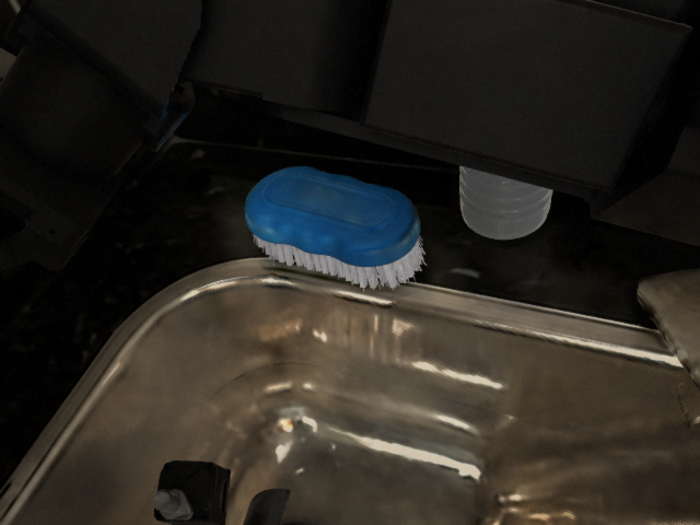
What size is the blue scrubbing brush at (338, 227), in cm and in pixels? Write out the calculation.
Actual size ≈ 13.1 cm
Endpoints: (246, 199), (424, 254)
Size in pixels = sqrt((424 - 246)^2 + (254 - 199)^2) = 186 px
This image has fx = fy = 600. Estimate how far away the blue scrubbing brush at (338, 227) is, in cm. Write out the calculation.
Distance = focal length * actual size / size in pixels = 600 * 13.1 / 186 = 42.3 cm
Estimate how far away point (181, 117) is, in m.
0.247
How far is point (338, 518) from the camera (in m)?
0.506
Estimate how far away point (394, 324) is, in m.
0.418
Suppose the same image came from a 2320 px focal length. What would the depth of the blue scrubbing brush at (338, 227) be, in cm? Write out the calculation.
Distance = focal length * actual size / size in pixels = 2320 * 13.1 / 186 = 163.4 cm
